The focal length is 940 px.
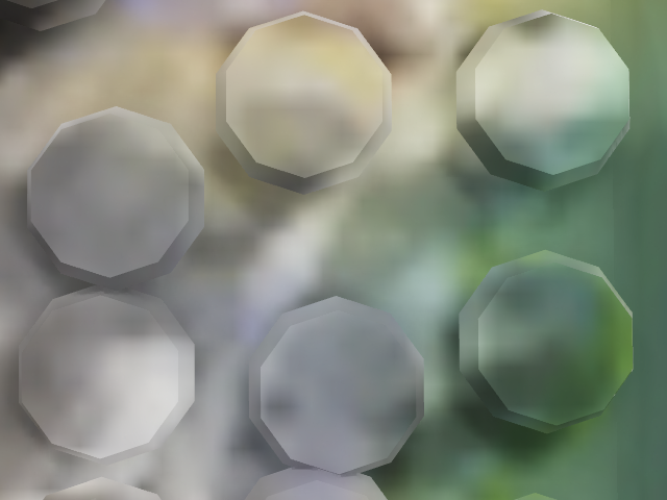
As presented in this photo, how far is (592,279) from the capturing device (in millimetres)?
70

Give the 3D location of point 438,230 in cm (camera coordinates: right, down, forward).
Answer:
(0.8, -0.2, 7.5)

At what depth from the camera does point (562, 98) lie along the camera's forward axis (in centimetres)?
6.9

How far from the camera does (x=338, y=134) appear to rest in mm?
68

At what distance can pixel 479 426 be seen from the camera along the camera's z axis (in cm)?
7.5

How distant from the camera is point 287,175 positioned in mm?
69

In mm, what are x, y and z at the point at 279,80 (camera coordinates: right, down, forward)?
(-4, -12, 68)

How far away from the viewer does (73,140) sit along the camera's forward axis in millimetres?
68

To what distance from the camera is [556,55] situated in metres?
0.07

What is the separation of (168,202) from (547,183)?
28mm

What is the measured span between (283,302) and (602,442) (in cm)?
2.8

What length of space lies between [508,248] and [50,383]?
3.7 centimetres

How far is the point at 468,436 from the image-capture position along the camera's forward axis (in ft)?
0.25

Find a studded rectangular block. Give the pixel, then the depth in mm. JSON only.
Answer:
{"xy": [133, 376], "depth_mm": 68}

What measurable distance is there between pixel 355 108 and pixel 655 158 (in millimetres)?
23
